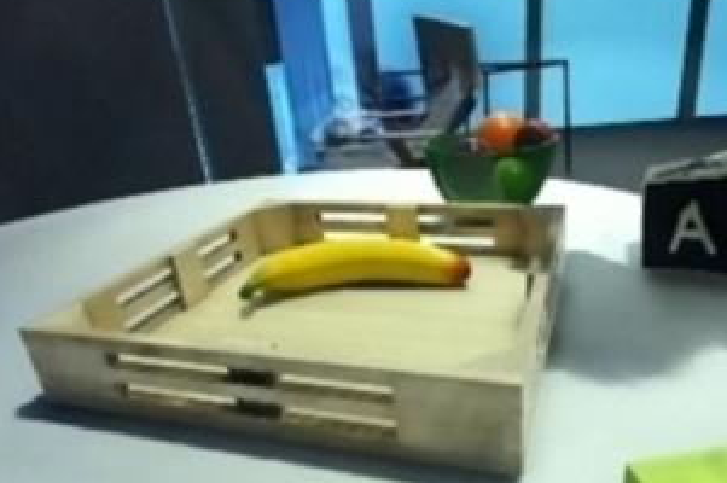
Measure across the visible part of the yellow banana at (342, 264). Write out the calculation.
Physical size ≈ 16.5 cm
Endpoints: (256, 272), (461, 255)
Apparent size = √((461 − 256)² + (272 − 255)²) = 206 px
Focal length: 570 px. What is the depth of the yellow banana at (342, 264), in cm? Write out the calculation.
Depth = focal length × physical size ÷ apparent size = 570 × 16.5 ÷ 206 = 45.7 cm
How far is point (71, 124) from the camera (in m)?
1.42
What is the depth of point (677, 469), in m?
0.20
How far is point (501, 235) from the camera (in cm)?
51.3
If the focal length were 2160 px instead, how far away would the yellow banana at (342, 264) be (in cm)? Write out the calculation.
Depth = focal length × physical size ÷ apparent size = 2160 × 16.5 ÷ 206 = 173.0 cm
